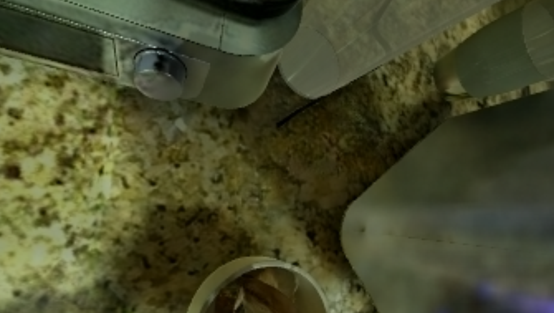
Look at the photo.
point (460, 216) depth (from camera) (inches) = 6.9
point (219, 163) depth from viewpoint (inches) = 8.6
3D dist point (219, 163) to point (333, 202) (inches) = 5.2
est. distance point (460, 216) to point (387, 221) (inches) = 2.0
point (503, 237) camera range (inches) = 6.0
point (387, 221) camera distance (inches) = 8.4
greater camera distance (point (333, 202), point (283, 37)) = point (333, 202)
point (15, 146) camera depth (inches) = 5.8
